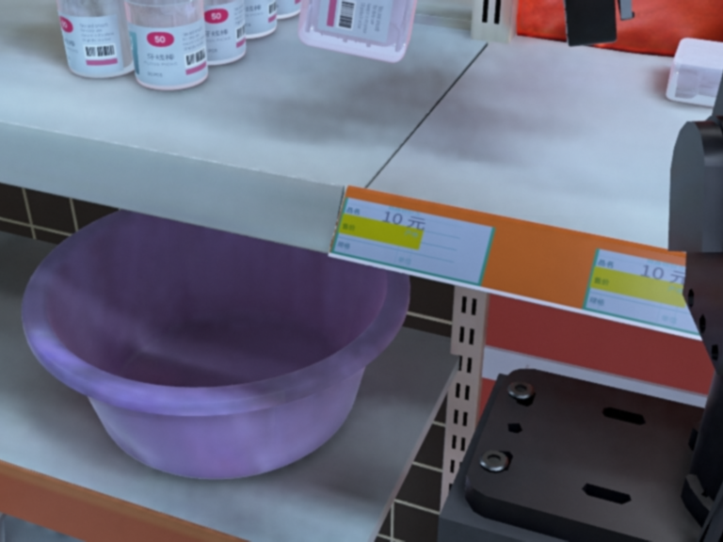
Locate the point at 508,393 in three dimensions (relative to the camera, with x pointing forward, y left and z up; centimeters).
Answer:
(34.5, -5.4, -4.5)

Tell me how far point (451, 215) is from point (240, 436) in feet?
1.003

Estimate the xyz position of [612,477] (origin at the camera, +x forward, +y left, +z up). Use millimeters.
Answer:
(310, -83, -68)

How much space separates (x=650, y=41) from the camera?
2.239 feet

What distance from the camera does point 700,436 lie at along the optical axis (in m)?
0.296

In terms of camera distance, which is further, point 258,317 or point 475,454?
point 258,317

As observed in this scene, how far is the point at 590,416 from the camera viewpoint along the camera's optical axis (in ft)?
1.099

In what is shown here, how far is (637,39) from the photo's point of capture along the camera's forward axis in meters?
0.684

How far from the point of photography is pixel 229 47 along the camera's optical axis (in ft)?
2.163

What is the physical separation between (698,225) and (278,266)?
0.661 m

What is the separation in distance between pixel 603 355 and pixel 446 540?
0.544 m

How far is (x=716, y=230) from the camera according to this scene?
0.250 metres

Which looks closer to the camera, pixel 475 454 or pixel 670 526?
pixel 670 526

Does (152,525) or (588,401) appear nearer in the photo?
(588,401)

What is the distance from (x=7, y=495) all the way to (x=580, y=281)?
19.83 inches

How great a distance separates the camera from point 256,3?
695 millimetres

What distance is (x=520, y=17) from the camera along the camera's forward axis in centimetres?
71.2

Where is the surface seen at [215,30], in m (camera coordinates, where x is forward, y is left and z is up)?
(0.648, 0.100, 0.165)

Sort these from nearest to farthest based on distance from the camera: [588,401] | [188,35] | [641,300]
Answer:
[588,401]
[641,300]
[188,35]

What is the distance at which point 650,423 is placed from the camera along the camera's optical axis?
0.332m

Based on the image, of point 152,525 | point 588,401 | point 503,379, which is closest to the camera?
point 588,401

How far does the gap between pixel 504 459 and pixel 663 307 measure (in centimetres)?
15.1
